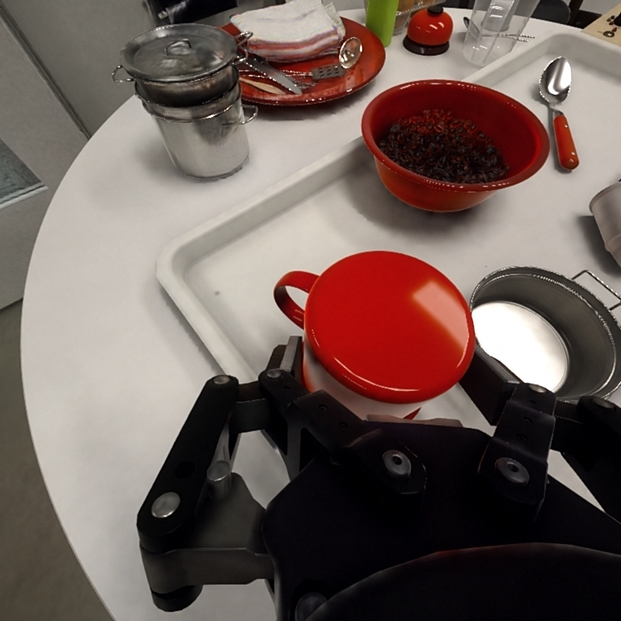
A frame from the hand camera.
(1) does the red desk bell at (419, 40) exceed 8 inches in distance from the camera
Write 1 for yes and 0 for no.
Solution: 1
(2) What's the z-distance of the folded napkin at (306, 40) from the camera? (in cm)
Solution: 42.5
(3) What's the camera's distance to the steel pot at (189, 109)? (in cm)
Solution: 26.2
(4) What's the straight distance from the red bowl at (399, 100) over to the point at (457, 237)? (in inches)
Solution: 6.1
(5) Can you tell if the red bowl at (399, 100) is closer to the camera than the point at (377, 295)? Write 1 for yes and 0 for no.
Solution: 0
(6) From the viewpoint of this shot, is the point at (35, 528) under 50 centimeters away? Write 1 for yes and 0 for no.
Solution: 0
